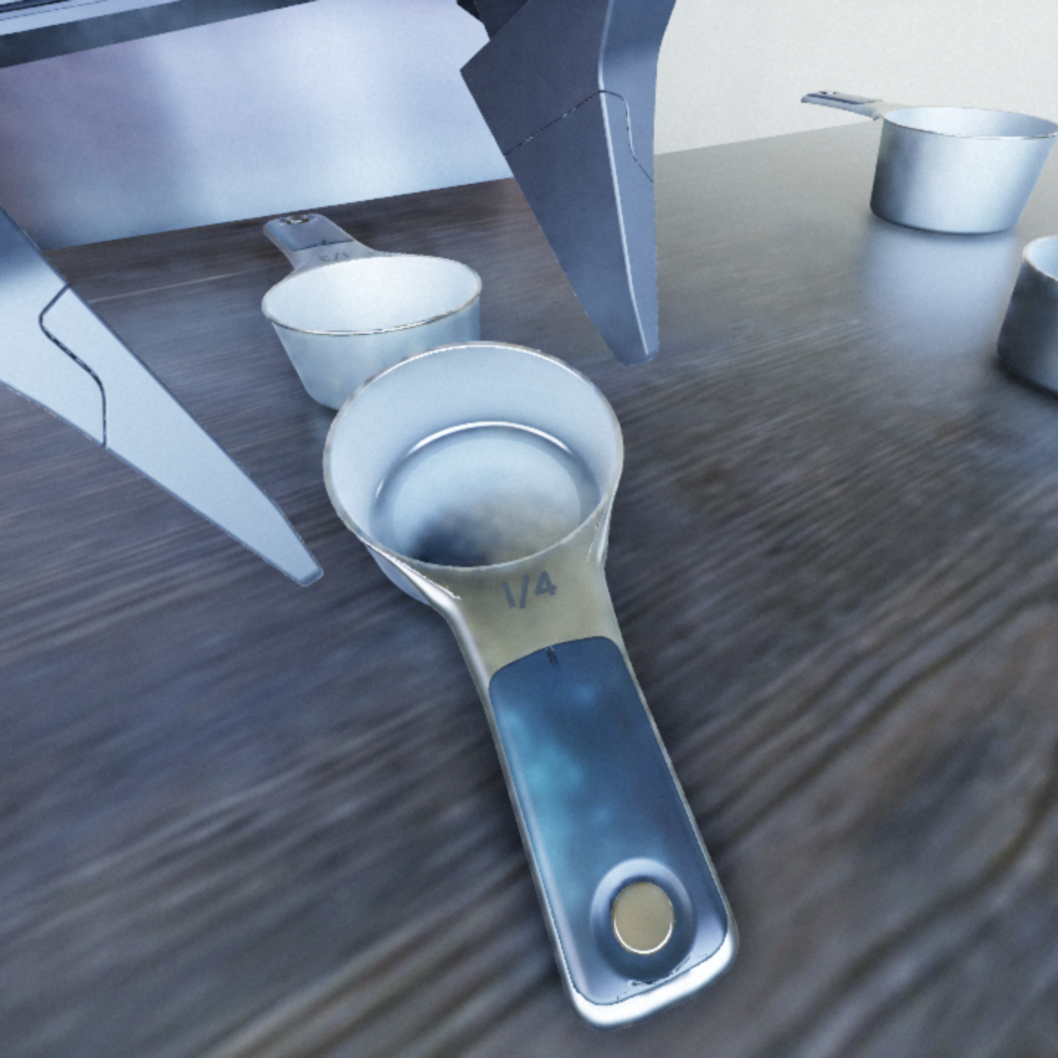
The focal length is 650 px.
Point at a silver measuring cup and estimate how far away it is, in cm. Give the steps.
Location: (519, 572)
Edge pixels: (422, 349), (719, 978)
Apparent size = √((719 - 422)² + (978 - 349)²) = 696 px
Actual size ≈ 13.2 cm
Distance from the camera = focal length × actual size / apparent size = 650 × 13.2 / 696 = 12.3 cm
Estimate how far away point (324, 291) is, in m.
0.22
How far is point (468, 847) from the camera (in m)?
0.10
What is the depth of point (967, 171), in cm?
31.7
